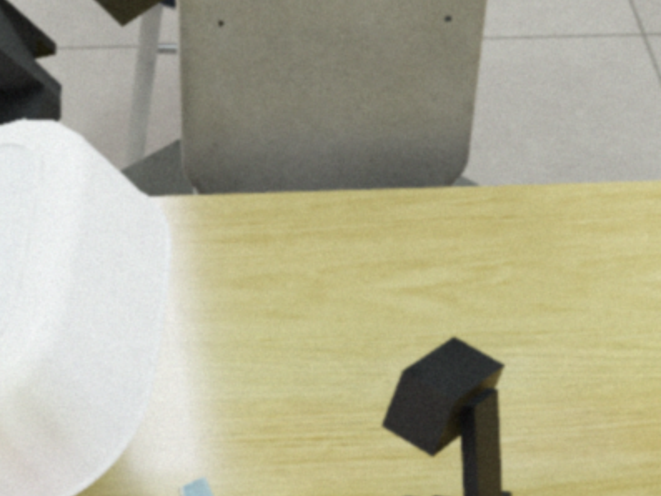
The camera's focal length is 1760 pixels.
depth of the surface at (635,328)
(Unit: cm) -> 99.6 centimeters
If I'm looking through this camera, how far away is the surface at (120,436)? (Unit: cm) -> 68.7 centimeters
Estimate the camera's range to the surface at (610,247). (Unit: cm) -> 104.6 centimeters
